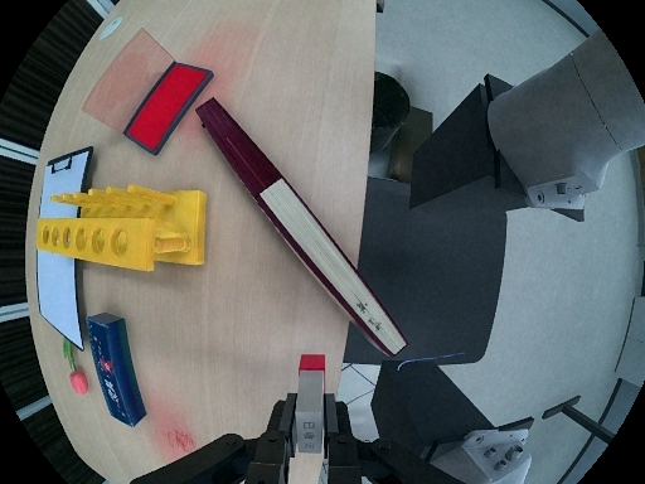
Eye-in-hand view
1. Quick one: depth of the dark red folding fan near (277, 197)?
Approximately 20.7 centimetres
2. What's the distance from my viewpoint to the pink tulip near (69, 348)?
Approximately 21.6 centimetres
3. How far into the scene is the yellow test tube rack near (130, 230), counting from the camera?
Approximately 14.0 centimetres
4. Has the surface at (480, 141) got more than 13 centimetres of space between it and the camera?
Yes
5. Estimate depth: the clipboard near (64, 282).
Approximately 21.4 centimetres
6. What depth does the camera see the surface at (378, 286) at?
Approximately 74.4 centimetres
7. how far away is the dark blue box near (127, 410) from the camera in this shot
Approximately 19.0 centimetres
8. Distance between the yellow test tube rack near (130, 230) and the dark blue box near (127, 410) please
Approximately 26.5 centimetres
